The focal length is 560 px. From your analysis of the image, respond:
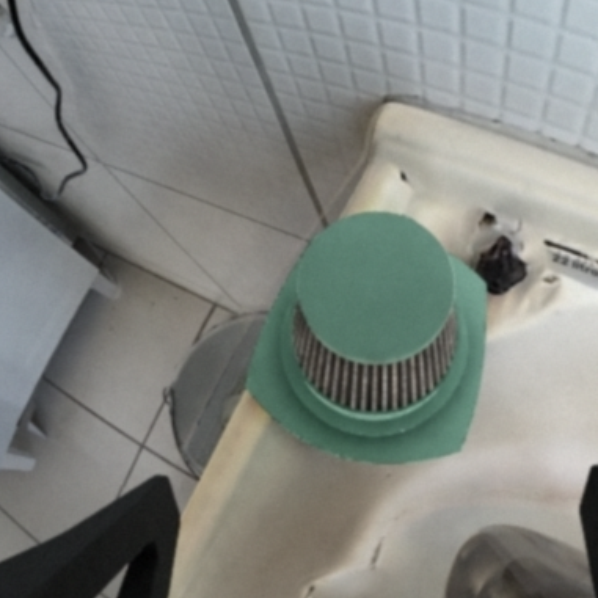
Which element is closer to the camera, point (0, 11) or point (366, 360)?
point (366, 360)

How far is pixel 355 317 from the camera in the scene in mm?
163

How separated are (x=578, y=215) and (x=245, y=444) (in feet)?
0.636

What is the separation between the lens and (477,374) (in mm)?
242

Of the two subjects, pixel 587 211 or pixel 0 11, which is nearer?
pixel 587 211

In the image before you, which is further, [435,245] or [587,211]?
[587,211]

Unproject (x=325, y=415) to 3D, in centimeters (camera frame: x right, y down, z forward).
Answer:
(1.1, 5.0, 23.5)

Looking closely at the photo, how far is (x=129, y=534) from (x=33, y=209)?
1.130 meters

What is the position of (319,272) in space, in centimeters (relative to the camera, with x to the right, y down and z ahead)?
(0.6, -0.8, 16.8)

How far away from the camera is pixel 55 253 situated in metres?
1.110

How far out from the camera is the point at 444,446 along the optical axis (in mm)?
235

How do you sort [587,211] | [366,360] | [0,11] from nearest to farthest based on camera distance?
1. [366,360]
2. [587,211]
3. [0,11]

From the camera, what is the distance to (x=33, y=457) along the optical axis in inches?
50.02

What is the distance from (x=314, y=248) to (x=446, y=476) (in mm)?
249

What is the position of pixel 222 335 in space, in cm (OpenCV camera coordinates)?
(-13.9, 6.5, 99.4)

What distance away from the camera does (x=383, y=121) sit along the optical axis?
0.278 m

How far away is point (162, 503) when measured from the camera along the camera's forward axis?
10.9 cm

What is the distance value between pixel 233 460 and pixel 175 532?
13.9 centimetres

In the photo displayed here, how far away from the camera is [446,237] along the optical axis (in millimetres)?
275

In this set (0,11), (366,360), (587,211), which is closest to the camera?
(366,360)

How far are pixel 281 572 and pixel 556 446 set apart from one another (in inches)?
8.76

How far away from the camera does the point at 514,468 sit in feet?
1.232

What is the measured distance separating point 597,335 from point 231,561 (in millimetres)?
225
